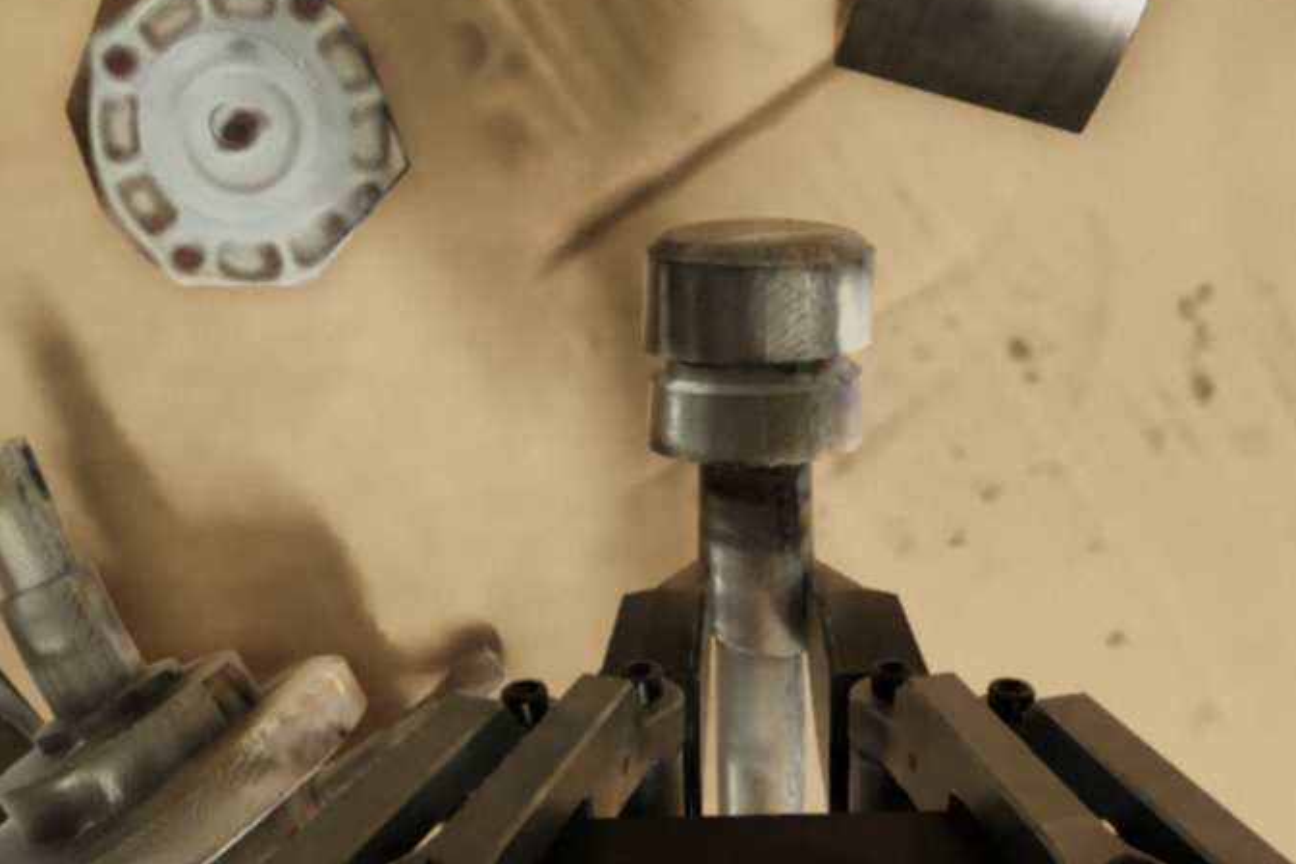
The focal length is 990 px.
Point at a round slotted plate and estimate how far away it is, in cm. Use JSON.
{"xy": [224, 180], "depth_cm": 24.3}
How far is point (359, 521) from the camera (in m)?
0.260
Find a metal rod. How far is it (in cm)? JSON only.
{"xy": [733, 286], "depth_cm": 14.4}
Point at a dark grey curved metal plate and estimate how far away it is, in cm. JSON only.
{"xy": [1011, 14], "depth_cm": 22.6}
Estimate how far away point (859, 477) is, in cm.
25.8
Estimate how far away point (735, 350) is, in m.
0.146
